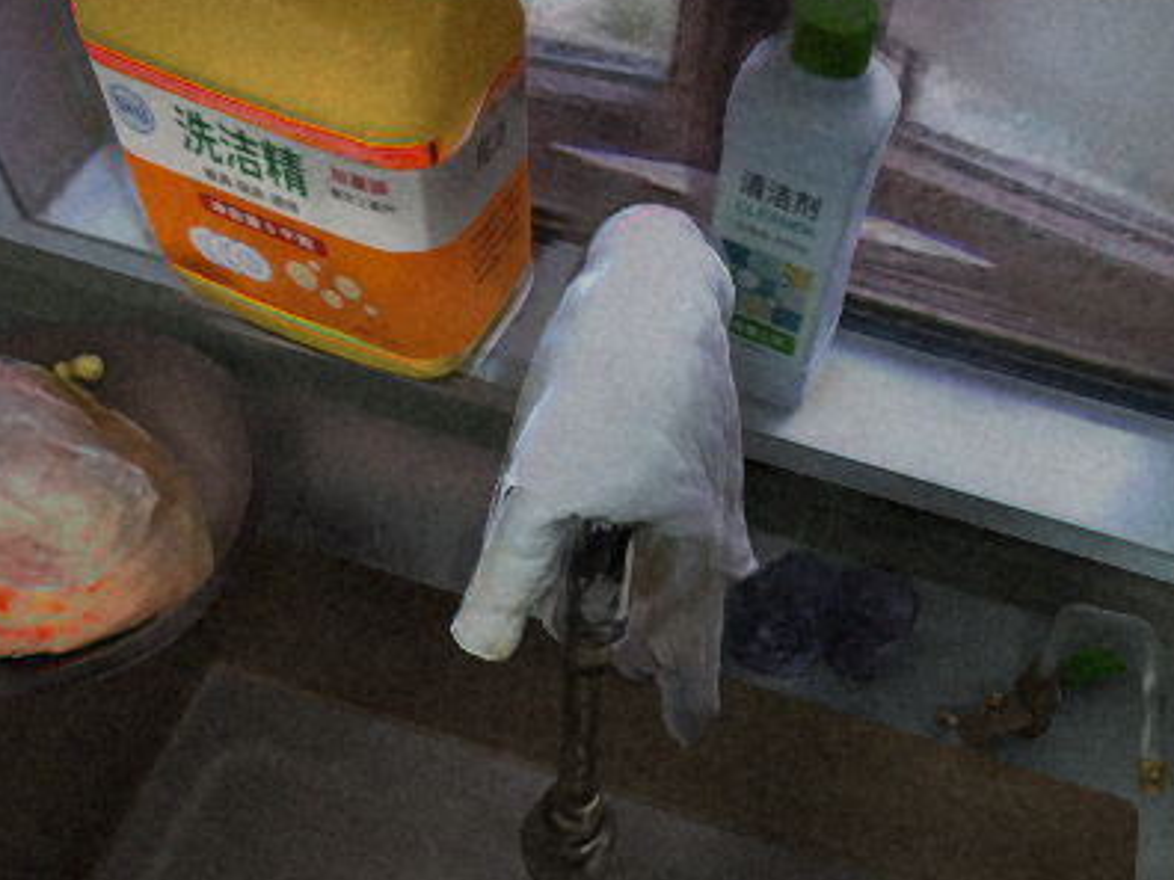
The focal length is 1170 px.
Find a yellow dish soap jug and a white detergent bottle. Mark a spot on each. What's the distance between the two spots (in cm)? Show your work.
Yellow dish soap jug: at (286, 194), depth ≈ 58.0 cm
White detergent bottle: at (793, 170), depth ≈ 57.3 cm
Gap across the image ≈ 25.2 cm
Depth gap = 58.0 − 57.3 = 0.7 cm
Distance = √(gap across the image² + depth gap²) = √(25.2² + 0.7²) = 25.2 cm
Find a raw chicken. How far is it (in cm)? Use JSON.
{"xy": [60, 546], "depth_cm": 59.6}
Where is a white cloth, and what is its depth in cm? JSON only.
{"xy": [612, 374], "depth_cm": 33.9}
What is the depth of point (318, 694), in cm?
86.8
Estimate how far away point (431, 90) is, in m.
0.524
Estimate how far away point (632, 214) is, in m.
0.379
